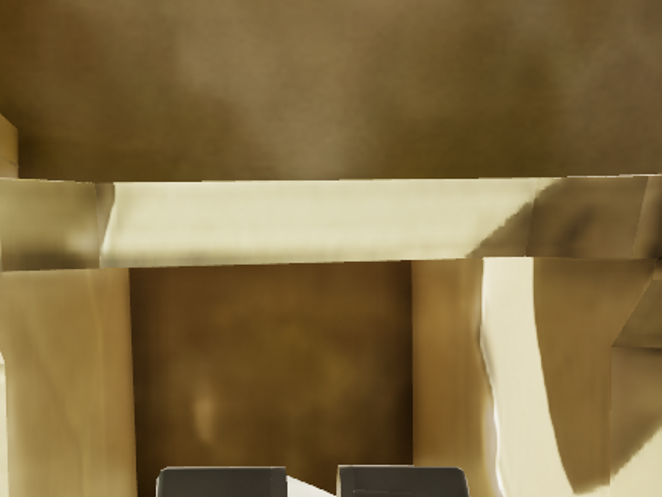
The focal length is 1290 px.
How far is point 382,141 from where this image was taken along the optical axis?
263mm

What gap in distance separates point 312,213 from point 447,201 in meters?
0.015

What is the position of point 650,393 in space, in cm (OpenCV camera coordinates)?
(3.7, 1.7, 15.0)

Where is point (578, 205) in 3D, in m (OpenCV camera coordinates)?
(0.027, -0.005, 0.144)

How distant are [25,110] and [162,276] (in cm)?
4.4

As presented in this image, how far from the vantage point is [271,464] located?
257mm

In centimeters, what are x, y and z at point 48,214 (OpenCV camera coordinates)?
(-3.1, -0.4, 13.8)

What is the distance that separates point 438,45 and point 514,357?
0.094 m

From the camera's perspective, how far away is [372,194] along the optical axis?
0.146 m

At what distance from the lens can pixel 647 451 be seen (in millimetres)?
150

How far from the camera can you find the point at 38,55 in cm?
25.6

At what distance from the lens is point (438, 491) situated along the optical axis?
78mm

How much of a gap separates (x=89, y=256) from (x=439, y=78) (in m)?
0.134

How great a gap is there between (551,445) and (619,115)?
0.367 feet

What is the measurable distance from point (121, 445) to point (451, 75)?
0.324ft

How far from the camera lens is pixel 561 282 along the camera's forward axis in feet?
0.549

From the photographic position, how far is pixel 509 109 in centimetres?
26.4

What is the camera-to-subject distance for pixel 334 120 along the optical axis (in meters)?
0.262
